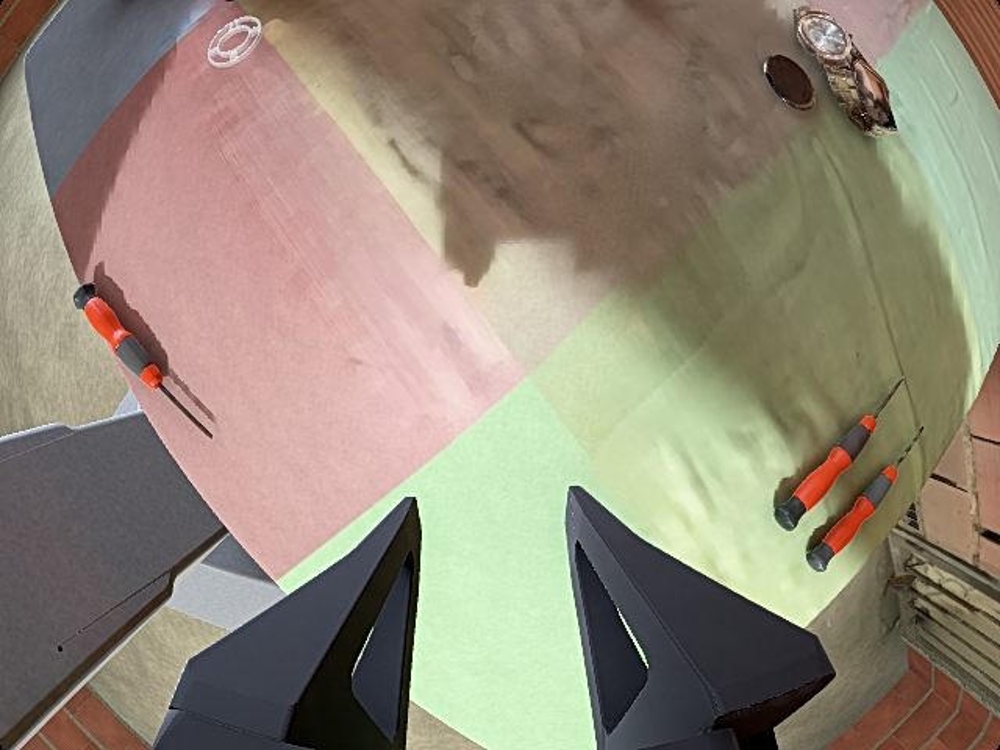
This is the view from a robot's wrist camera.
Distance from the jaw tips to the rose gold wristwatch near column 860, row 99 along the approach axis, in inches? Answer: 4.7 in
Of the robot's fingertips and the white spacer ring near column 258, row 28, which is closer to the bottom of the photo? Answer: the robot's fingertips
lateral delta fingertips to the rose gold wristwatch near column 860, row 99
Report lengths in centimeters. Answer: right by 22.3 cm
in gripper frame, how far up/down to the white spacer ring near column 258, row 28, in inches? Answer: up by 7.2 in
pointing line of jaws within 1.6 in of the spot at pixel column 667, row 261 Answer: no
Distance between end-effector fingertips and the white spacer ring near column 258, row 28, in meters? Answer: 0.264 m
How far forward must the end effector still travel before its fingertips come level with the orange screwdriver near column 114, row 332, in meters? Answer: 0.075 m
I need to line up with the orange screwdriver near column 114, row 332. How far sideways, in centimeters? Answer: left by 19.6 cm
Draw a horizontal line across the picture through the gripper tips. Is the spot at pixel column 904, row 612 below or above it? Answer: below
